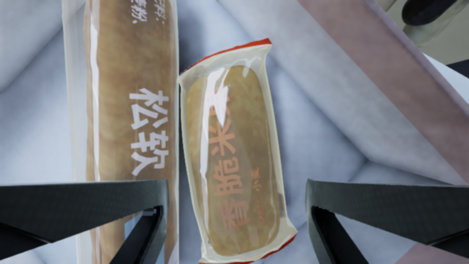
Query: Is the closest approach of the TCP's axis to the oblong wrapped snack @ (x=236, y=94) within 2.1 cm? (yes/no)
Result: no
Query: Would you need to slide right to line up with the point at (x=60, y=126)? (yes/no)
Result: no
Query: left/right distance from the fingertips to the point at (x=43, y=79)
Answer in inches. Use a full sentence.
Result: Seen from the wrist camera, the point at (x=43, y=79) is offset from the fingertips by 4.4 in left.
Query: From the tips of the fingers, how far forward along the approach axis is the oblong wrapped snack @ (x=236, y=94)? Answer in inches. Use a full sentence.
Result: In the pointing direction, the distance still to close between the jaws and the oblong wrapped snack @ (x=236, y=94) is 0.4 in.
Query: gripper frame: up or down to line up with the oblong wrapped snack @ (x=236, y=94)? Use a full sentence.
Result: In the gripper's frame, the vertical direction toward the oblong wrapped snack @ (x=236, y=94) is up.
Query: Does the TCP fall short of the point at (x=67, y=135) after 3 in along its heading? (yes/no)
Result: no
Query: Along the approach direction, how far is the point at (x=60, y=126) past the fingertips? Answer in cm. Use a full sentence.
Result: In the pointing direction, the distance still to close between the jaws and the point at (x=60, y=126) is 3.6 cm.
